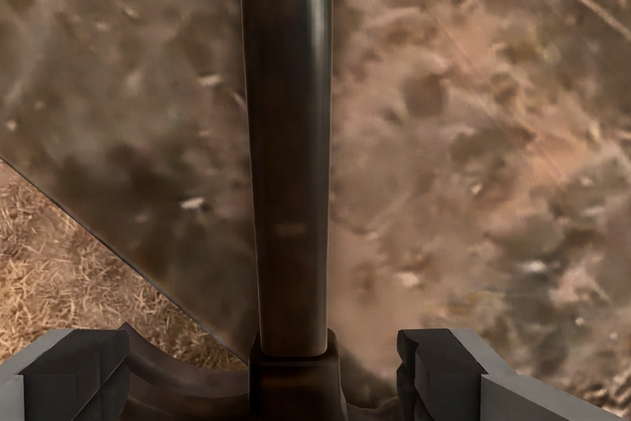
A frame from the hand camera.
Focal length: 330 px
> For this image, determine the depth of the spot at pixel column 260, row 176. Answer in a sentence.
It's about 10.9 cm away.
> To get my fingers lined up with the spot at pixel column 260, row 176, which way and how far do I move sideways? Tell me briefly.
0.5 cm to the left, more or less.
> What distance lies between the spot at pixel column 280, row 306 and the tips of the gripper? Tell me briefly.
About 3.7 cm from the spot at pixel column 280, row 306.
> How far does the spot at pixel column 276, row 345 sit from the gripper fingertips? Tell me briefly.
4.1 cm away.
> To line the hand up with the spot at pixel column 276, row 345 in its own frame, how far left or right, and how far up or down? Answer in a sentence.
It's 0.1 cm to the right and 1.8 cm down in the gripper's frame.
